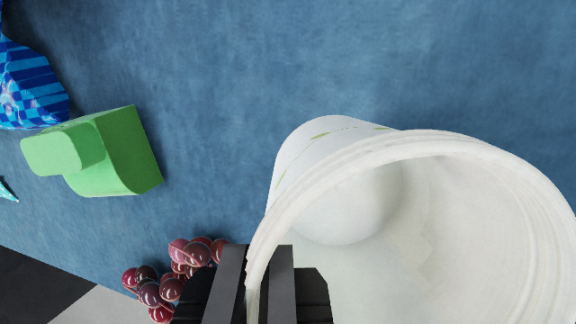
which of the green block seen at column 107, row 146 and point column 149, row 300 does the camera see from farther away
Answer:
Point column 149, row 300, it's more distant.
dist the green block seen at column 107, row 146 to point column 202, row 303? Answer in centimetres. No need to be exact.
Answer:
Approximately 21cm.
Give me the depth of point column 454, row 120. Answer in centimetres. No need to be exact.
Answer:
19cm, roughly.
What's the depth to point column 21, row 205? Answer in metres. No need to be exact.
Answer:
Point column 21, row 205 sits about 0.41m away.
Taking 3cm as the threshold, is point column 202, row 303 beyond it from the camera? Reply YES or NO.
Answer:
YES.
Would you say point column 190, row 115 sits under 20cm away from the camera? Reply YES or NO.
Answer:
NO.
